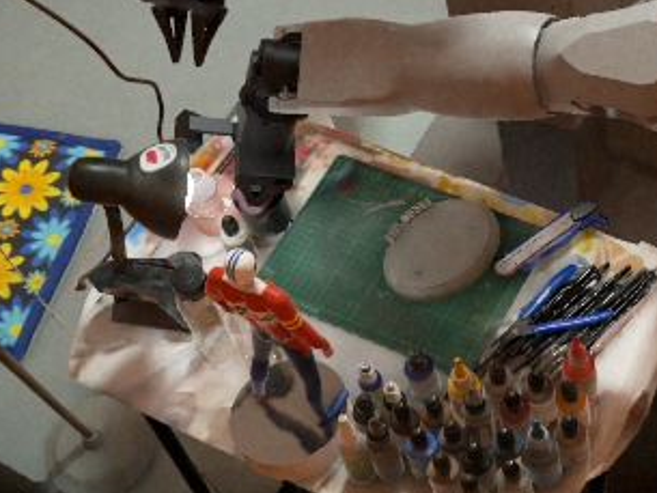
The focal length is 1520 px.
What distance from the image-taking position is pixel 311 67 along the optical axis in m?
1.574

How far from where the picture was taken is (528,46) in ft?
4.690

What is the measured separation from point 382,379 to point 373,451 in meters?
0.109

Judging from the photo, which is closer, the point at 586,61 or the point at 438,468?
the point at 586,61

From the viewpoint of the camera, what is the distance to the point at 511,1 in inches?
75.47

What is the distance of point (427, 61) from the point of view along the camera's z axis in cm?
148.6

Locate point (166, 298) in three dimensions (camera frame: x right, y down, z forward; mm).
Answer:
(-191, 61, 1789)

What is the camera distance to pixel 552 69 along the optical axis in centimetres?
141.6

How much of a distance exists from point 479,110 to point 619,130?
0.897 meters

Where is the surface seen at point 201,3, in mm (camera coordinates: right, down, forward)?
(-155, -296, 1848)

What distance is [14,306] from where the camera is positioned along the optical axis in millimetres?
2753

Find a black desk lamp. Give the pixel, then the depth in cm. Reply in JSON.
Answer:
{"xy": [147, 181], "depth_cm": 161.3}

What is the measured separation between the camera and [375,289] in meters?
1.781

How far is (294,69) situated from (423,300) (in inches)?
12.74

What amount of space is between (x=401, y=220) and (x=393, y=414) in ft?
0.931

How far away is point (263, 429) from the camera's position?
1663 millimetres

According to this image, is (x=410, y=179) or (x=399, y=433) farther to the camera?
(x=410, y=179)
